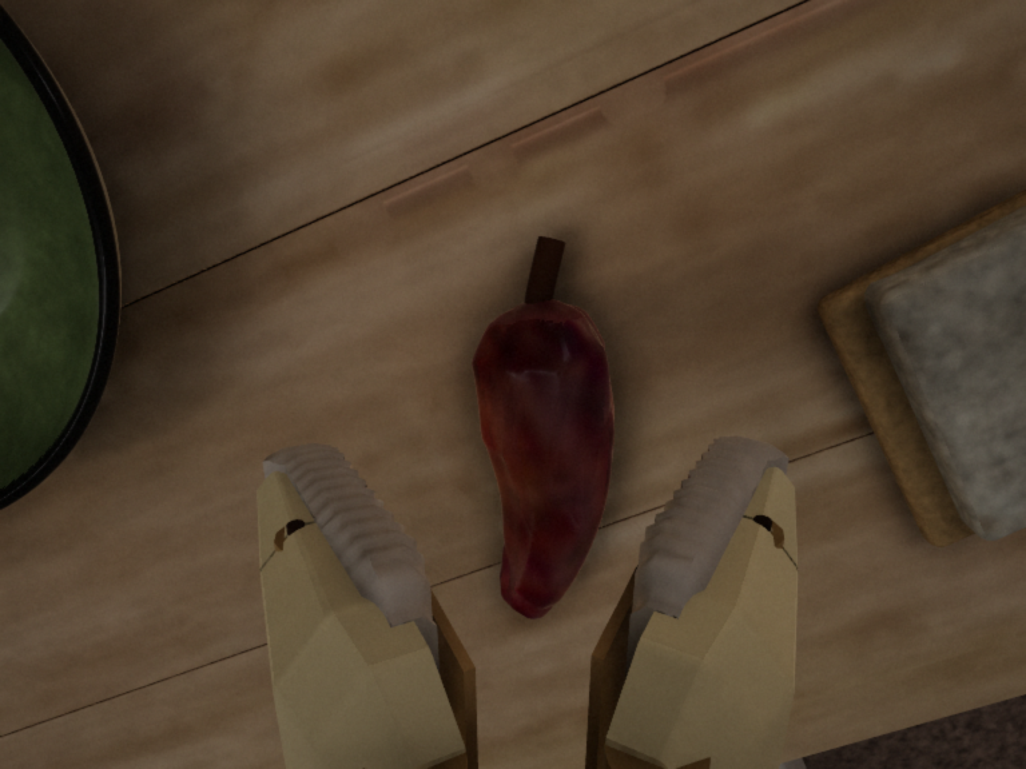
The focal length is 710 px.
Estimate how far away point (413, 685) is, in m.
0.090
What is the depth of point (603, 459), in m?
0.248
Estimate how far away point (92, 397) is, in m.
0.218
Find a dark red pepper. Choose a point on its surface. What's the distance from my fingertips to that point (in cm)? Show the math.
Where the fingertips would meet: at (523, 484), depth ≈ 17.9 cm
Dark red pepper: at (543, 489), depth ≈ 24.9 cm
Ahead = object depth − fingertip depth = 24.9 − 17.9 = 7.0 cm
Right of the fingertips ≈ 0.8 cm
Down from the fingertips ≈ 1.2 cm
Total distance = √(ahead² + right² + down²) = √(7.0² + 0.8² + 1.2²) = 7.1 cm
